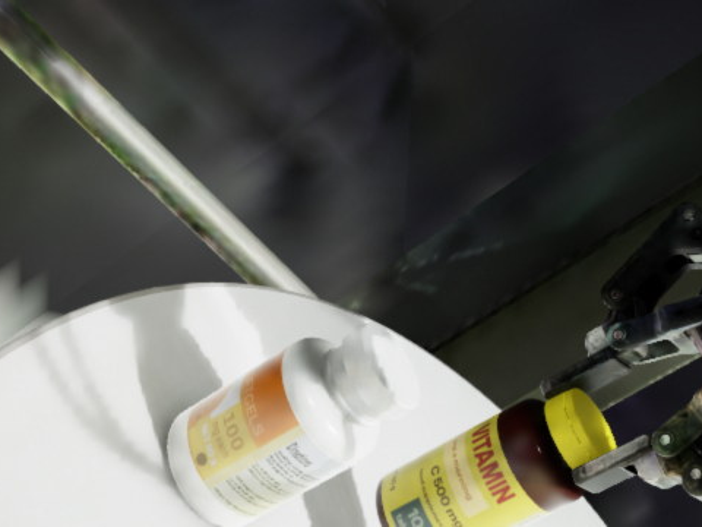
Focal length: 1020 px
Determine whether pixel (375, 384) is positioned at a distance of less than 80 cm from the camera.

Yes

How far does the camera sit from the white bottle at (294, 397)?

Approx. 41.0 cm

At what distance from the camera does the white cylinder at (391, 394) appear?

Approx. 40.5 cm

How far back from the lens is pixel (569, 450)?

Approx. 44.5 cm

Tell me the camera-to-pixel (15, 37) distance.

Approx. 84.2 cm

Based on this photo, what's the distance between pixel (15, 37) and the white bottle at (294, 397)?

Approx. 55.3 cm

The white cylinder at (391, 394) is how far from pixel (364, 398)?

Approx. 1.1 cm

